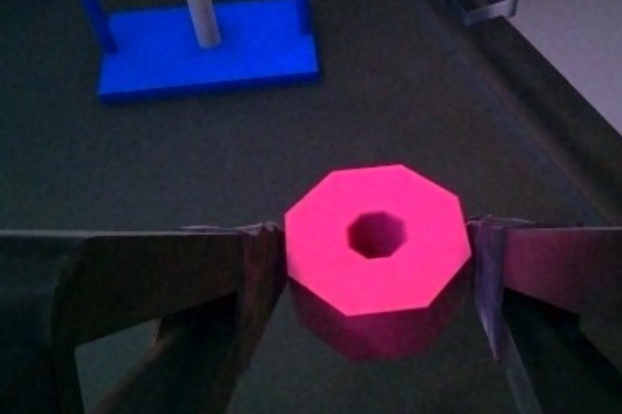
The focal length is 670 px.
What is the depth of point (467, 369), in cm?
17.5
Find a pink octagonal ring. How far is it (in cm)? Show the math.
Position in the image: (384, 268)
Opposite edges: (369, 167), (388, 357)
Apparent span = √((388 − 369)² + (357 − 167)²) = 191 px
Real span ≈ 3.8 cm
Distance = focal length × real span ÷ apparent span = 670 × 3.8 ÷ 191 = 13.3 cm
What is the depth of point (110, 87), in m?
0.233
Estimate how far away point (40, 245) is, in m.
0.061
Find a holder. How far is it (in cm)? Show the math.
Position in the image: (180, 40)
Opposite edges: (97, 36), (309, 14)
Apparent span = √((309 − 97)² + (36 − 14)²) = 213 px
Real span ≈ 7.5 cm
Distance = focal length × real span ÷ apparent span = 670 × 7.5 ÷ 213 = 23.6 cm
